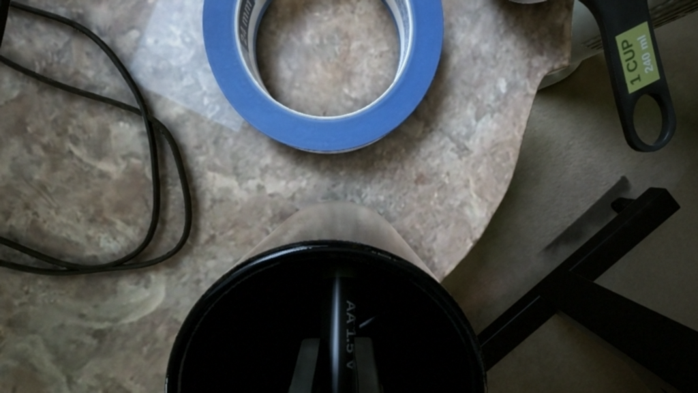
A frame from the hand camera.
Query: If I'm looking through this camera, how far away is the blue tape roll at <407, 89>, in inches? Leave out the unit.
Result: 5.3
Query: how far away is the blue tape roll at <407, 89> from the spot at <321, 385>
Answer in inches. Leave out the unit.
Result: 4.8
Query: Need depth of the black cable at <4, 6> from the camera. Answer in inches. Leave out the unit.
Result: 5.0
Query: Need depth of the black measuring cup at <626, 28> from the camera. Answer in inches. Leave out the unit.
Result: 4.9
Query: Camera-to-spot at <321, 385> range, in inches? Leave out the unit.
Result: 3.7
Query: What's the distance from my viewpoint to the spot at <552, 7>, in inches? Leave out the unit.
Result: 6.1
